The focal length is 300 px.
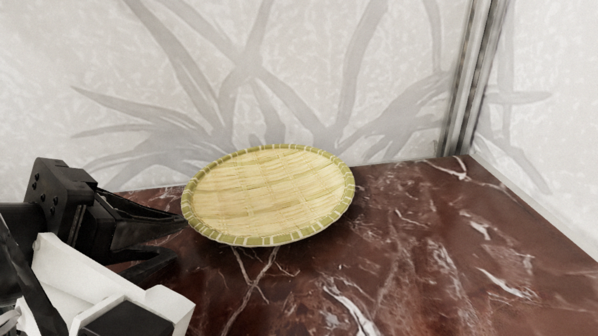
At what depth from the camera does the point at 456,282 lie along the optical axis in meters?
0.23

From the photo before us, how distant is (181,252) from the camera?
0.908 ft

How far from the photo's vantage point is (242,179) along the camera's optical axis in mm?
355

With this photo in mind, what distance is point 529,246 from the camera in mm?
257

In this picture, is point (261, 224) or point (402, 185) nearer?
point (261, 224)

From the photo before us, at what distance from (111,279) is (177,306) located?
0.04 m

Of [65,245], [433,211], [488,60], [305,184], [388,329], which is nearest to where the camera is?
[65,245]

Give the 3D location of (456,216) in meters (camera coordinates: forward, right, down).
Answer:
(0.293, 0.152, 0.046)

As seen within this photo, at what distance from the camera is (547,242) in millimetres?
259

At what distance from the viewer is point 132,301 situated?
152mm

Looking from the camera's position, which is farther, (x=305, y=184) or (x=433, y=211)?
(x=305, y=184)

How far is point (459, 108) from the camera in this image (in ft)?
1.33

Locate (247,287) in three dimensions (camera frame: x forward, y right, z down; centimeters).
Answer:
(24.0, -4.1, 9.4)

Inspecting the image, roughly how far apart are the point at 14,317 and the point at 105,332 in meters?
0.05

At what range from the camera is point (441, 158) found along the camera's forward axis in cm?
38.3

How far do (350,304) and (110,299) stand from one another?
153mm

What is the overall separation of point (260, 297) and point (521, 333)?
0.579ft
